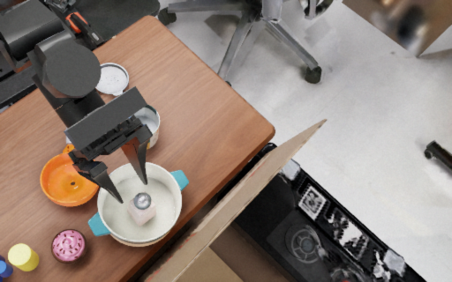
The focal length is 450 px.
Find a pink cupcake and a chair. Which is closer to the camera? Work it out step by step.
Pink cupcake: at (65, 241), depth ≈ 63.5 cm
Chair: at (274, 10), depth ≈ 129.4 cm
Depths: 63.5 < 129.4
Closer to the camera: pink cupcake
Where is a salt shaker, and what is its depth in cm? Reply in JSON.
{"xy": [140, 215], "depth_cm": 66.0}
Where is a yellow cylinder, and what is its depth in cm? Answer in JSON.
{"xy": [17, 257], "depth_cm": 60.7}
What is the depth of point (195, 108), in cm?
81.8
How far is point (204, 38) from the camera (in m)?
1.805
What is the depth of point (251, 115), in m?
0.835
